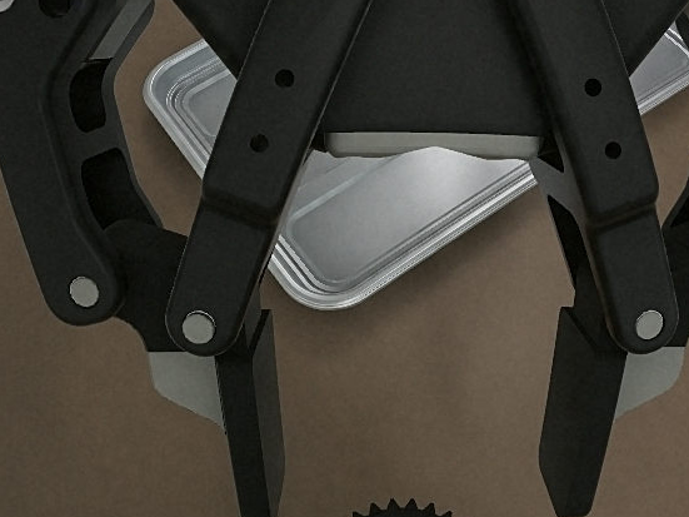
(1) does the spot at pixel (637, 511) sit closer to the lens than the spot at pixel (146, 267) does
(Y/N)
Solution: N
(2) camera to the spot at pixel (370, 40) distance pls
Use a full sentence.
Solution: The distance between the lens and the spot at pixel (370, 40) is 0.080 metres.
(3) Tell me which of the spot at pixel (66, 298) and the spot at pixel (131, 73) is more distant from the lens. Use a full sentence.
Solution: Of the spot at pixel (66, 298) and the spot at pixel (131, 73), the one farther from the camera is the spot at pixel (131, 73).
